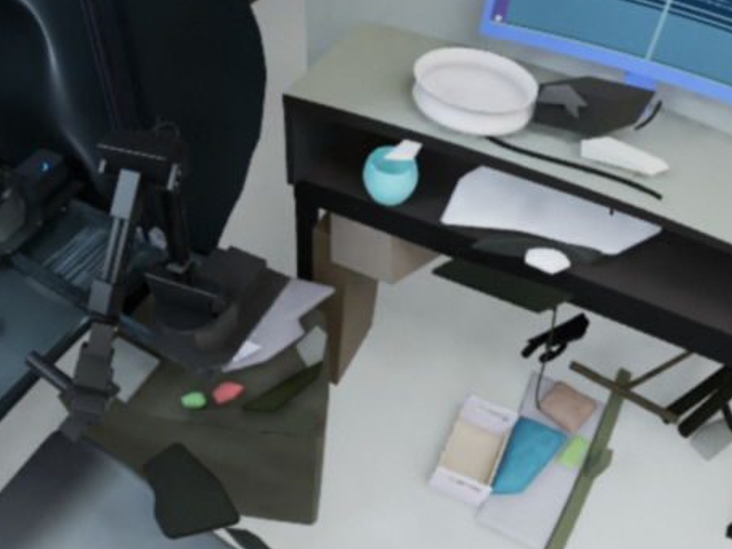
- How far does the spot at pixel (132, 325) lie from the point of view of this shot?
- 865 mm
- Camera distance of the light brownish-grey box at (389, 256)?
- 1206 mm
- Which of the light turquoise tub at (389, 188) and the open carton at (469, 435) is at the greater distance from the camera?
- the open carton
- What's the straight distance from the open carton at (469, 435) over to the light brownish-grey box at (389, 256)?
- 705 mm
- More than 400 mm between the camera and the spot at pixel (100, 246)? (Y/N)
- Y
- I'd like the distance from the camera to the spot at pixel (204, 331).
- 786 mm
